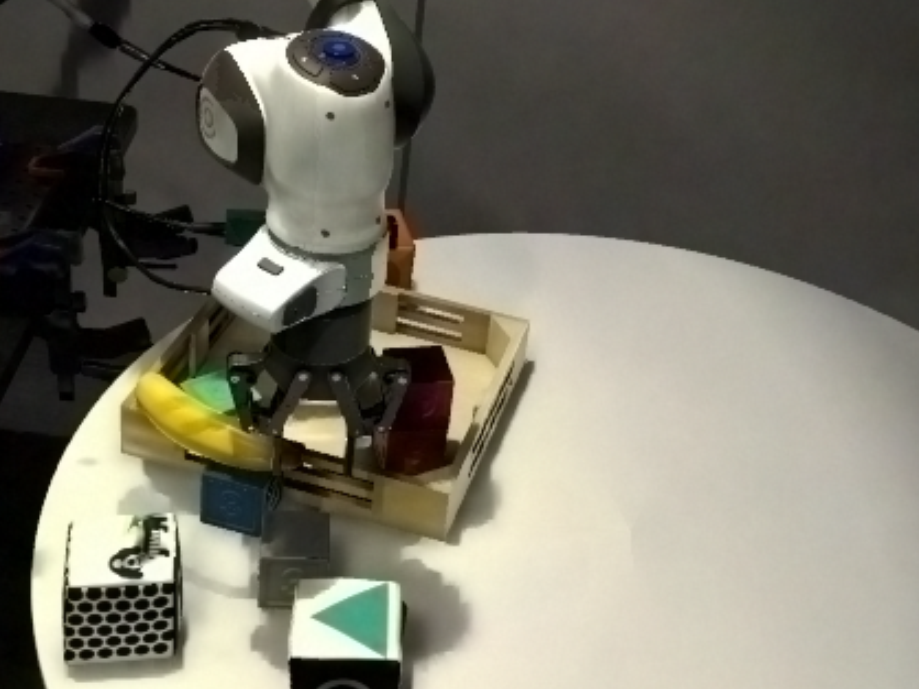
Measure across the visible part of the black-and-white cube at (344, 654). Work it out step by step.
Physical span ≈ 7.9 cm
Edges: (288, 654), (401, 654)
Apparent span = 401 - 288 = 113 px
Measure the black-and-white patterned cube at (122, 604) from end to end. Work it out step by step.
Physical span ≈ 10.7 cm
Edges: (117, 515), (126, 662)
Apparent span = √((126 - 117)² + (662 - 515)²) = 147 px
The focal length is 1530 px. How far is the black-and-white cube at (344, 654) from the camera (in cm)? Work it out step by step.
Distance = focal length · physical span / apparent span = 1530 · 7.9 / 113 = 107.0 cm
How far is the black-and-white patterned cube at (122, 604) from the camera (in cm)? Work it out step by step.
Distance = focal length · physical span / apparent span = 1530 · 10.7 / 147 = 111.4 cm
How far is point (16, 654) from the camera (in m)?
2.073
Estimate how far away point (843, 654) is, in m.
1.222
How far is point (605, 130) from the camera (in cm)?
237.6
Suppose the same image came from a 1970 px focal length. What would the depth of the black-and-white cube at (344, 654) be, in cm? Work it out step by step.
Distance = focal length · physical span / apparent span = 1970 · 7.9 / 113 = 137.7 cm
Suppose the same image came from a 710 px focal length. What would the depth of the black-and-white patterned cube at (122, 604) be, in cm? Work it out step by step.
Distance = focal length · physical span / apparent span = 710 · 10.7 / 147 = 51.7 cm
